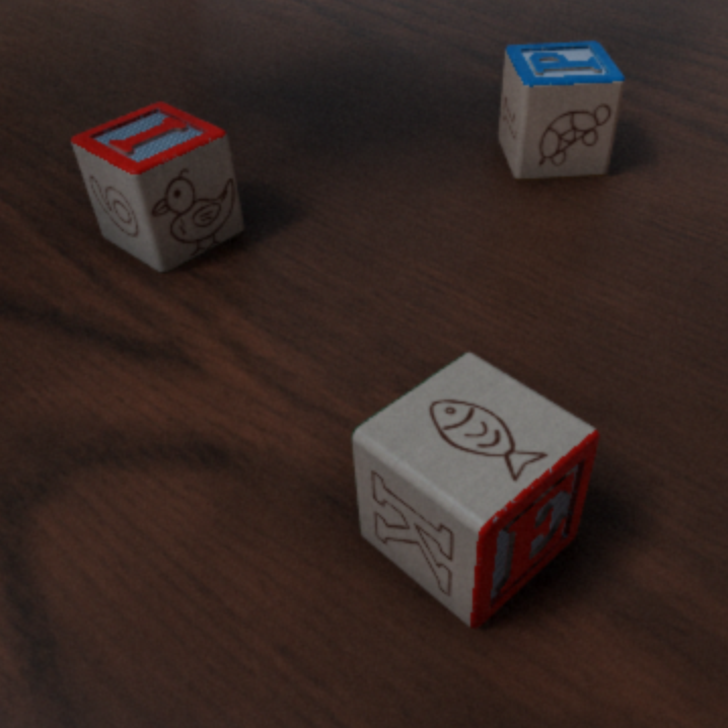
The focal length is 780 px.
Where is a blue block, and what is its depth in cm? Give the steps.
Location: (583, 98)
Edges: (561, 42), (561, 178)
Apparent size = 178 - 42 = 136 px
True size ~ 4.2 cm
Distance = focal length * true size / apparent size = 780 * 4.2 / 136 = 24.1 cm
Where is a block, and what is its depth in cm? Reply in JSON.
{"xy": [499, 514], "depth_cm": 12.0}
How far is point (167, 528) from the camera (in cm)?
15.7
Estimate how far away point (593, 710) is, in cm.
13.0
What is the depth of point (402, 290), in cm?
21.0
